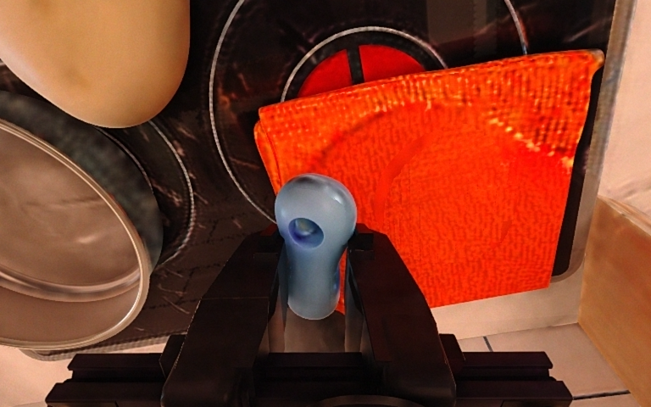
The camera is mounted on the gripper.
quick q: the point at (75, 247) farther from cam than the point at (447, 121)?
yes

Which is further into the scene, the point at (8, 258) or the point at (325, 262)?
the point at (8, 258)

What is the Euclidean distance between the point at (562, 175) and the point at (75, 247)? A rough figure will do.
roughly 8 inches

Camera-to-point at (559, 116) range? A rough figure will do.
roughly 4 inches

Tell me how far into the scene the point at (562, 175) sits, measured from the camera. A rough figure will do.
roughly 5 inches

